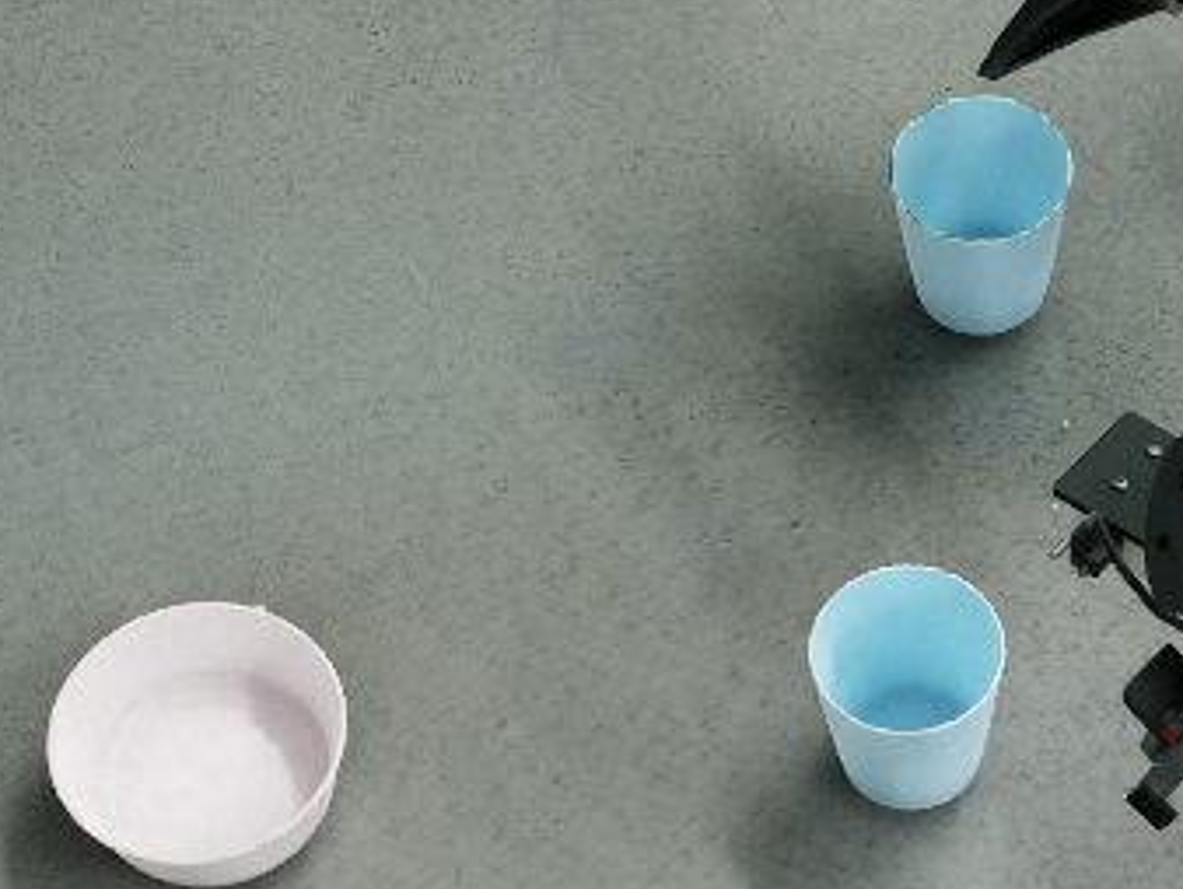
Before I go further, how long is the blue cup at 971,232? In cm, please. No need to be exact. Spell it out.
Eleven centimetres

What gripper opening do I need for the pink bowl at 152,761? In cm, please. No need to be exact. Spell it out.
Twelve centimetres

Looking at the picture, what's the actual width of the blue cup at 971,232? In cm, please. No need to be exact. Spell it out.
Seven centimetres

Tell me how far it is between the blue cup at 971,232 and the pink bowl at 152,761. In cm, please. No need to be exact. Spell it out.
Forty-four centimetres

